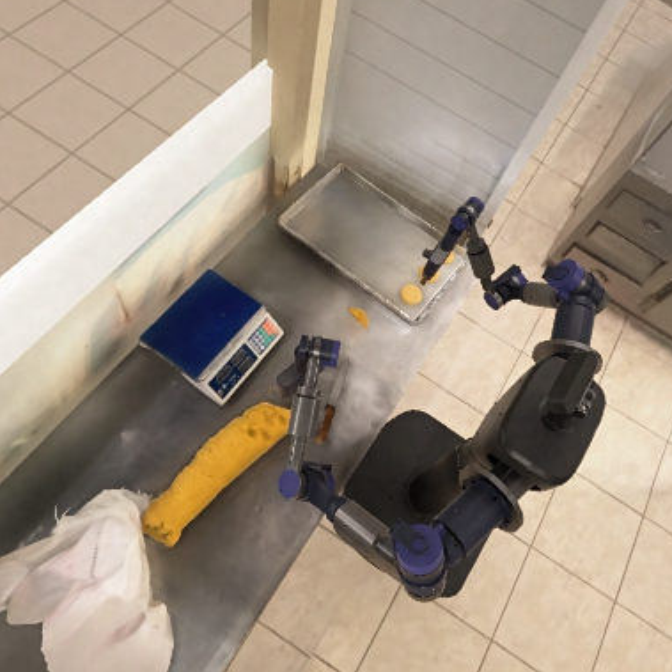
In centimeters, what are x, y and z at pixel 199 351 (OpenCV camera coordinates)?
(-41.1, 4.9, 174.3)

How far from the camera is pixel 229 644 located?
60.15 inches

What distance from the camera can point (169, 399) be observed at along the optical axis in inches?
70.26

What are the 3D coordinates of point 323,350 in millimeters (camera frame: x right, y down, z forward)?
(-30, 36, 1441)

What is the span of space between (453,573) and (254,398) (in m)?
1.026

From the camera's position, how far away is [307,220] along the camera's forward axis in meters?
2.101

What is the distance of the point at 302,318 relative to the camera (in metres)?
1.966

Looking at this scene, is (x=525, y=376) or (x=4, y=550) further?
(x=4, y=550)

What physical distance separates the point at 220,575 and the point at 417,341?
0.969 metres

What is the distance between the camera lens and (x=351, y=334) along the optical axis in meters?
1.966

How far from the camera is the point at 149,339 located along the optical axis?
5.704 feet

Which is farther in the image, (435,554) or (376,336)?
(376,336)

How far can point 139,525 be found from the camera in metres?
1.585

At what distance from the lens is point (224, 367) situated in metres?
1.772

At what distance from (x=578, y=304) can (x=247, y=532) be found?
112.6 cm

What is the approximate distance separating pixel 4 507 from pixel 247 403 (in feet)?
2.314

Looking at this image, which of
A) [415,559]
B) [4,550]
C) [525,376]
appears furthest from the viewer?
[4,550]
